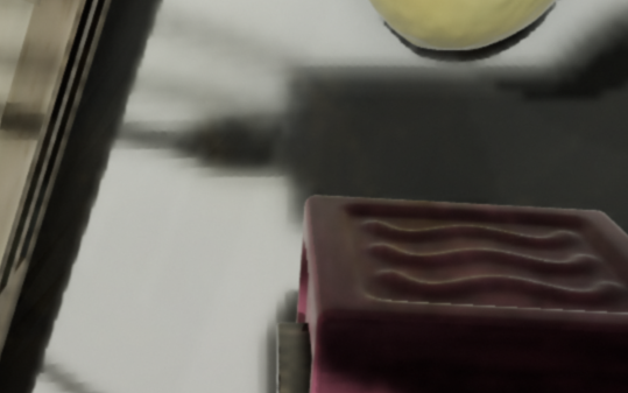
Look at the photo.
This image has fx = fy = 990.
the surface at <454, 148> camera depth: 0.267 m
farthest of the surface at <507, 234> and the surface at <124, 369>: the surface at <124, 369>
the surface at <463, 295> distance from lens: 0.132 m
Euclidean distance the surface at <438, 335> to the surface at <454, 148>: 0.151 m
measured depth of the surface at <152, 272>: 0.273 m
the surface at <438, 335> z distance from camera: 0.121 m
